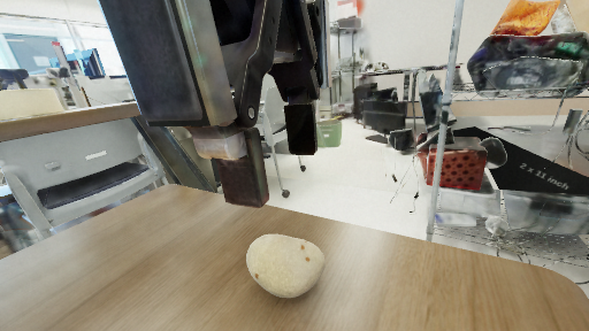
quick q: the potato toy @ (299, 269) farther from cam than the surface at (216, 147)? Reply YES or NO.
YES

What's the spatial distance between the surface at (426, 307) and the potato toy @ (299, 269)? Give it in inches. Roughly is fine.
About 3 inches, straight-line.

Is the gap between the camera and the surface at (64, 146) smaller than 51 inches? Reply YES or NO.
YES

Estimate how far from the lens the surface at (468, 276) is. Give it in inches. Roughly is fine.
6 inches.

